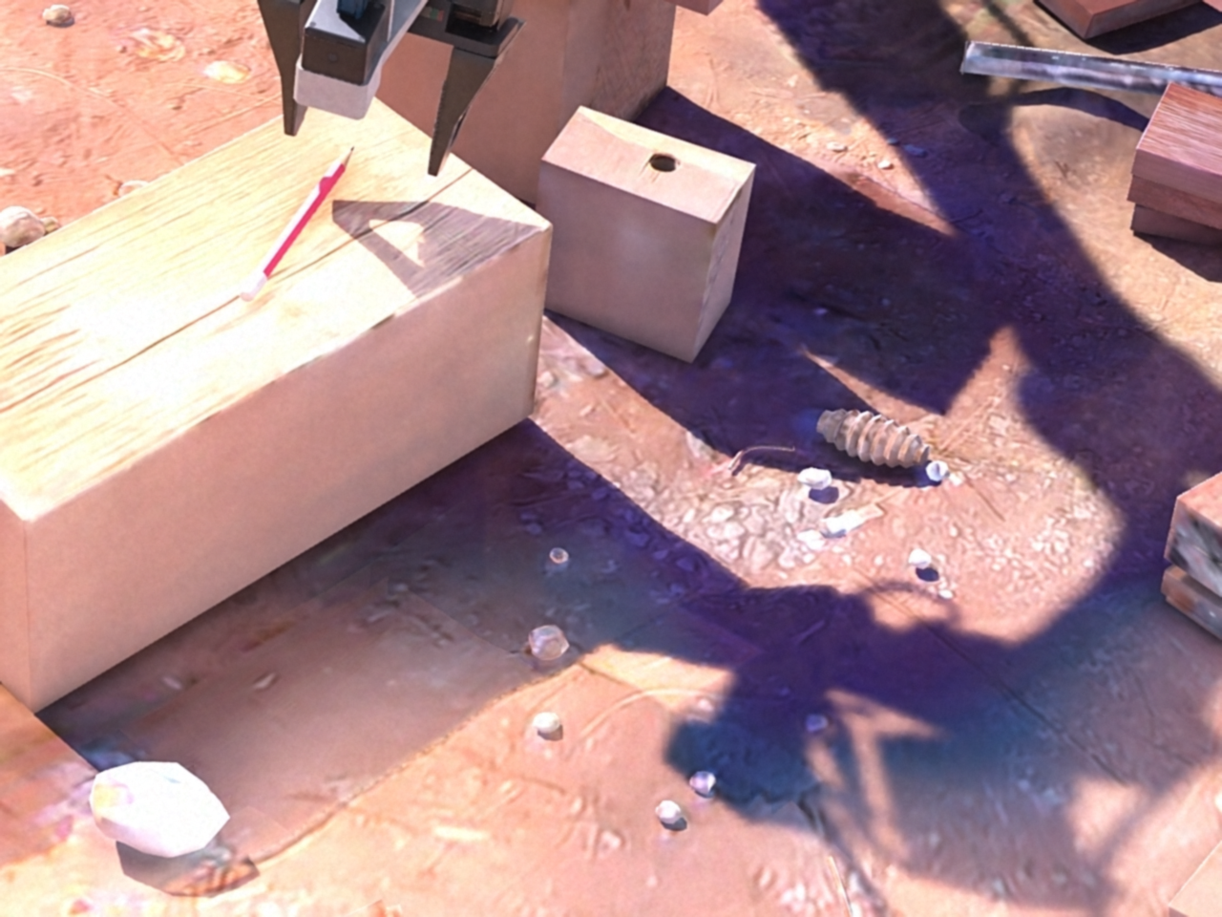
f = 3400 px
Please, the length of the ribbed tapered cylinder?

0.06 metres.

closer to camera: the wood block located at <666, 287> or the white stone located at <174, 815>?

The white stone.

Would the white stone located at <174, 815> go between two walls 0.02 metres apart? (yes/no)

No.

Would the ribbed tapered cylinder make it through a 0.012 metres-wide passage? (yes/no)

No.

